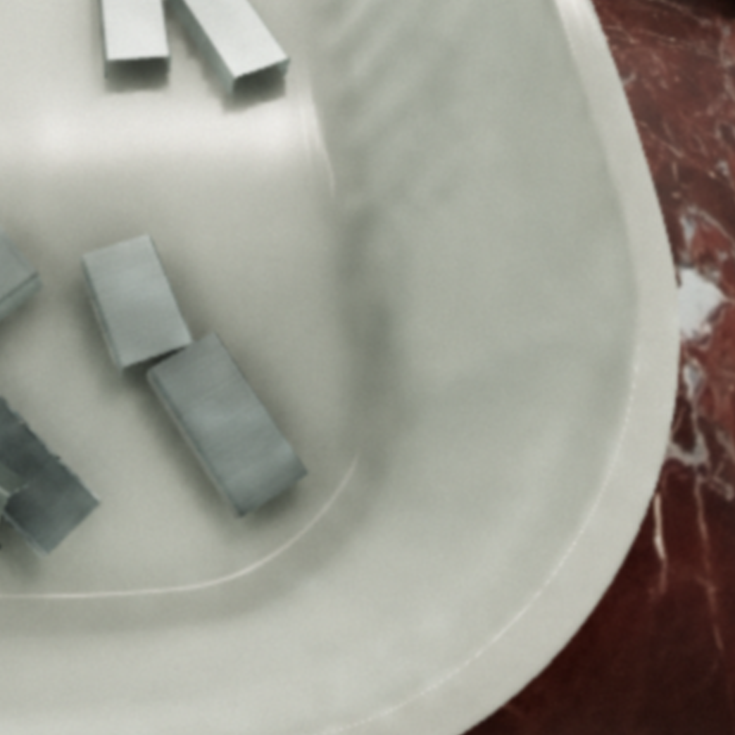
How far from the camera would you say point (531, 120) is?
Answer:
The distance from the camera to point (531, 120) is 0.093 metres.
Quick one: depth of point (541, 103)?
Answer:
Point (541, 103) sits 0.091 metres from the camera.
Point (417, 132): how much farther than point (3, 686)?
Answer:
Compared with point (3, 686), point (417, 132) is farther from the lens by 0.044 metres.
